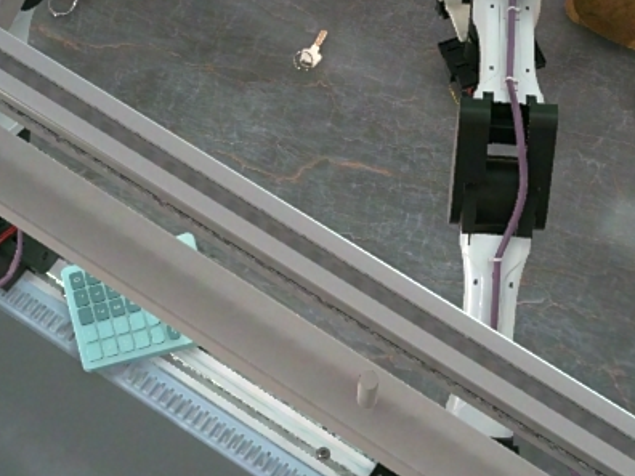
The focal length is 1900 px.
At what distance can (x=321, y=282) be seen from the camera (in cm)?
92.6

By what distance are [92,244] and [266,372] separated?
0.382 ft

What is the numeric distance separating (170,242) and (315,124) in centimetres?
110.1

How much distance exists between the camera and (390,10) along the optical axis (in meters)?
2.15

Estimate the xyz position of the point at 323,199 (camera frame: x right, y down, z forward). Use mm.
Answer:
(6, -42, 2050)

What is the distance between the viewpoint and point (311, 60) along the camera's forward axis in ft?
6.95

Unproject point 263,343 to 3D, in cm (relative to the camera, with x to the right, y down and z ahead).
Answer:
(-2.8, 5.4, 97.4)

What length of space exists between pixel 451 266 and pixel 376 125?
18.6 centimetres

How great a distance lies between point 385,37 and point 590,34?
23.2 centimetres

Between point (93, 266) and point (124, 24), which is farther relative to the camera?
point (124, 24)

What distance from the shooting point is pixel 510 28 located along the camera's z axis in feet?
5.79

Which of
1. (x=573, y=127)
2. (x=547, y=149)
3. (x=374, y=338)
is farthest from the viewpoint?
(x=573, y=127)

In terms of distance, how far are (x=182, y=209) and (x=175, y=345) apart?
3.353 feet

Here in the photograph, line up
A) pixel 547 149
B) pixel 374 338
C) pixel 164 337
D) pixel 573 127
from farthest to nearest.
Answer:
pixel 573 127 > pixel 164 337 > pixel 547 149 > pixel 374 338

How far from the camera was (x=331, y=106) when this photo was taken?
2097 millimetres

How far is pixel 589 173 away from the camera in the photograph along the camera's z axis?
2067 mm

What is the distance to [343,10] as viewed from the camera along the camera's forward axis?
2.15m

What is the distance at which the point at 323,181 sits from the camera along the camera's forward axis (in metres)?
2.06

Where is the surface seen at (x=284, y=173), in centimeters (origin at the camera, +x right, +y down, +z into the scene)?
(-3.6, -7.0, 206.3)

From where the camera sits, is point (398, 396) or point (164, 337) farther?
point (164, 337)

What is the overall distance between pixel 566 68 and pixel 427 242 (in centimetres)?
26.9

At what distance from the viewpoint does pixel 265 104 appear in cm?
209.7

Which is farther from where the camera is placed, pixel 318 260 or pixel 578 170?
pixel 578 170
